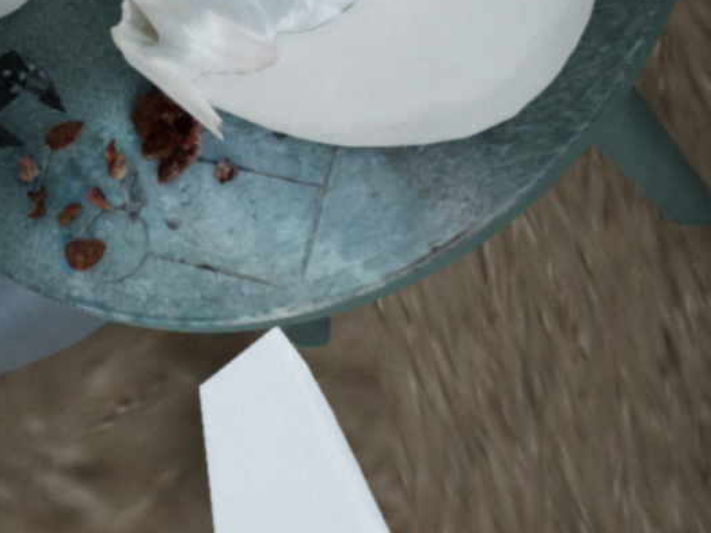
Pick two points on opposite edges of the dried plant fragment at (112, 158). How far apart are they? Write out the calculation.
Real size ≈ 3.7 cm
Edges: (105, 146), (123, 177)
Apparent size = sqrt((123 - 105)^2 + (177 - 146)^2) = 36 px
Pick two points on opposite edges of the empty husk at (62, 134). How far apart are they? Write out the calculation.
Real size ≈ 4.4 cm
Edges: (44, 146), (81, 122)
Apparent size = sqrt((81 - 44)^2 + (146 - 122)^2) = 44 px
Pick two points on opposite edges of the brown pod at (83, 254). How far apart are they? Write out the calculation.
Real size ≈ 3.6 cm
Edges: (65, 254), (101, 254)
Apparent size = 101 - 65 = 36 px
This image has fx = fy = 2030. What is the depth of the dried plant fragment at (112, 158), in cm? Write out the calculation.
Distance = focal length * real size / apparent size = 2030 * 3.7 / 36 = 208.6 cm
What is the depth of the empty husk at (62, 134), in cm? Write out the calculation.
Distance = focal length * real size / apparent size = 2030 * 4.4 / 44 = 203.0 cm
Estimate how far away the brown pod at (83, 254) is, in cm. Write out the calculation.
Distance = focal length * real size / apparent size = 2030 * 3.6 / 36 = 203.0 cm
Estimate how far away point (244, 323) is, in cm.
191.3
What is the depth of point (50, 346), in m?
2.739
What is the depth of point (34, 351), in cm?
273.7
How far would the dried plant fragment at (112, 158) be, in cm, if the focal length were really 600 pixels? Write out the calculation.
Distance = focal length * real size / apparent size = 600 * 3.7 / 36 = 61.7 cm
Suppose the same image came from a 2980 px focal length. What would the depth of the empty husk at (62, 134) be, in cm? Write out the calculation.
Distance = focal length * real size / apparent size = 2980 * 4.4 / 44 = 298.0 cm
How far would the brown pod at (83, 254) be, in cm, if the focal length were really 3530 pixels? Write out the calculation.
Distance = focal length * real size / apparent size = 3530 * 3.6 / 36 = 353.0 cm
